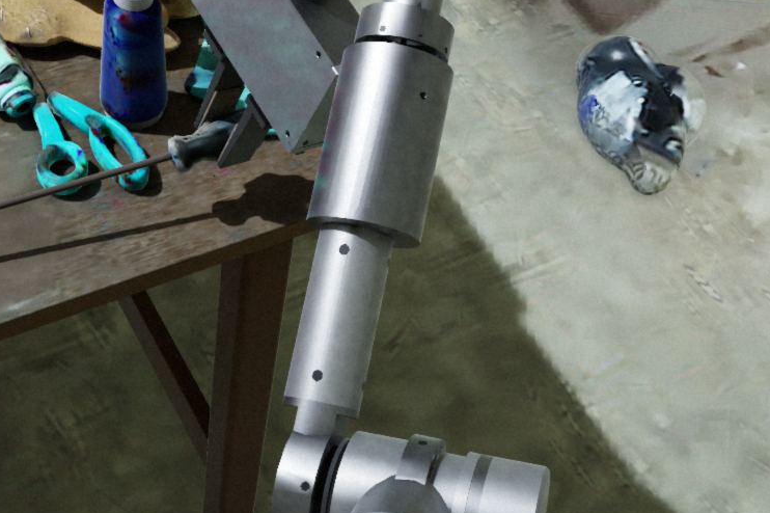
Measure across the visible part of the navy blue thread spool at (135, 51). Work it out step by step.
True span ≈ 4.6 cm
Opposite edges: (101, 51), (164, 51)
Span in the image = 164 - 101 = 63 px
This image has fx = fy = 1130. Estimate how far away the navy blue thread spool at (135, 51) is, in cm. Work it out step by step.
Distance from the camera = focal length * true span / span in the image = 1130 * 4.6 / 63 = 82.5 cm
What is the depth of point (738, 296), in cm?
198.9
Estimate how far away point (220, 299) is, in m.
1.07
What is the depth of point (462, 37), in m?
2.31
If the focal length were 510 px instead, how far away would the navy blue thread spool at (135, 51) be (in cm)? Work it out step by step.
Distance from the camera = focal length * true span / span in the image = 510 * 4.6 / 63 = 37.2 cm
